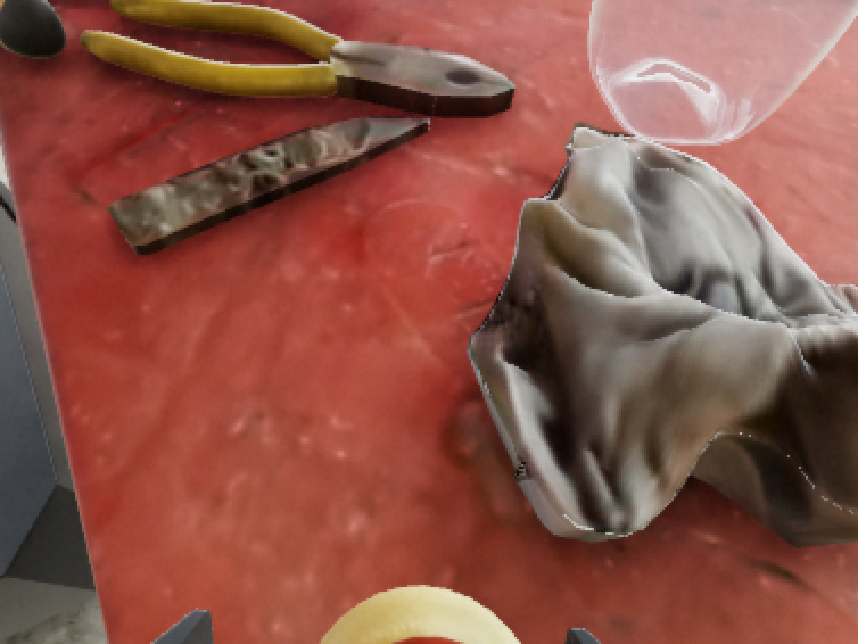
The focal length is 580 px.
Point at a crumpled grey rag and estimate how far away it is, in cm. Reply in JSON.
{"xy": [838, 424], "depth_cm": 14.5}
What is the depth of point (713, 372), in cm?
14.9
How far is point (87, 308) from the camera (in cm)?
20.1
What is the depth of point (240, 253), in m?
0.212
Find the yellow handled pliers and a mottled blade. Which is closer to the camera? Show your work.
Yellow handled pliers: pixel (456, 94), depth ≈ 23.3 cm
Mottled blade: pixel (158, 224), depth ≈ 20.9 cm
Compare the depths: 20.9 < 23.3
Closer: mottled blade
